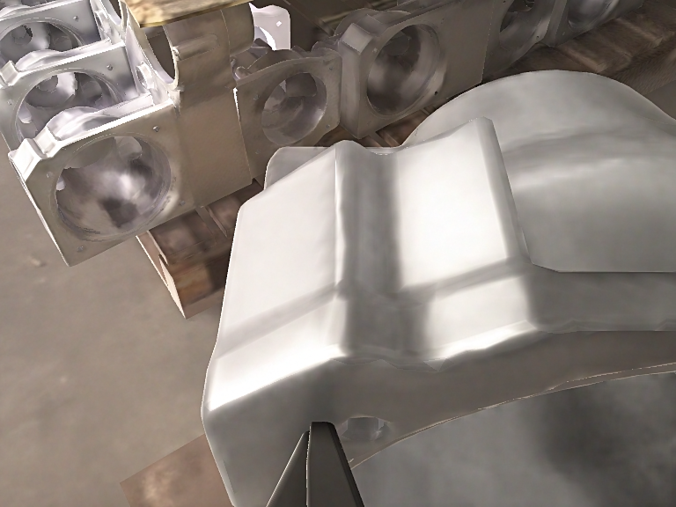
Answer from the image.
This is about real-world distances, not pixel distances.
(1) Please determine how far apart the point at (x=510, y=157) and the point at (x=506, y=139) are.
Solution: ~1.6 cm
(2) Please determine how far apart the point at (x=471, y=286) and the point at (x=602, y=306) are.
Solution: ~1.9 cm
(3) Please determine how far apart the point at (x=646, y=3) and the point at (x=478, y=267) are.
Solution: ~149.2 cm
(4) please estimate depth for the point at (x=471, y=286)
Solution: ~9.5 cm
